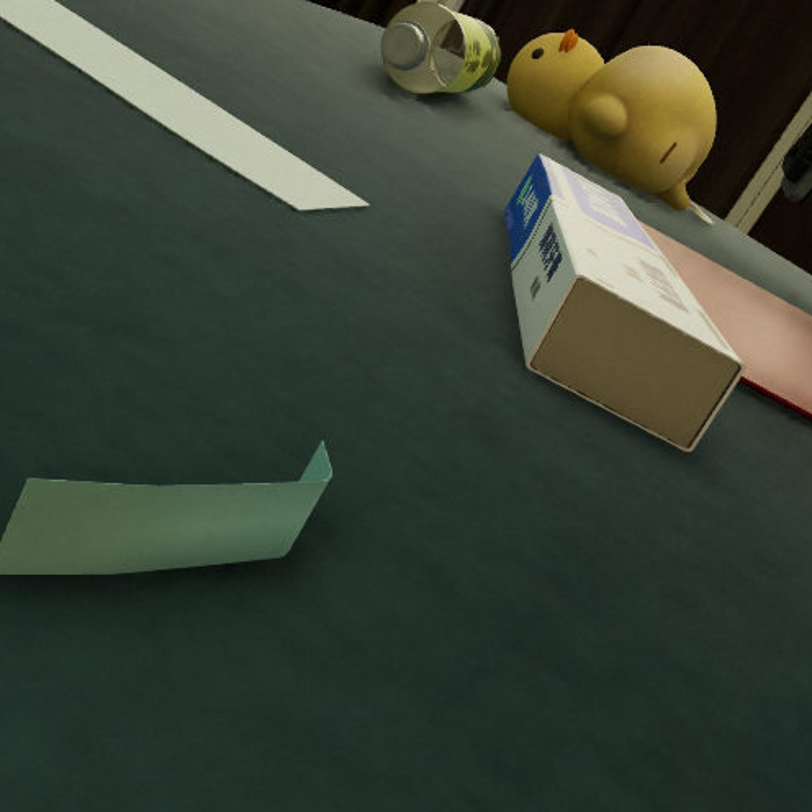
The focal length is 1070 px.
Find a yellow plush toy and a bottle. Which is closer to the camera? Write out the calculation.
Yellow plush toy: pixel (657, 90), depth ≈ 89.4 cm
Bottle: pixel (470, 41), depth ≈ 76.8 cm
Depths: 76.8 < 89.4
Closer to the camera: bottle
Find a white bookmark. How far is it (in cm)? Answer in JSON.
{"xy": [36, 7], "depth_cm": 44.3}
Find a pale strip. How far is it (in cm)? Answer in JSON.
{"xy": [275, 511], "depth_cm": 18.2}
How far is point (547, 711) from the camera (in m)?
0.194
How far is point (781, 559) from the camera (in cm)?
32.3
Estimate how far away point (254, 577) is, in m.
0.185
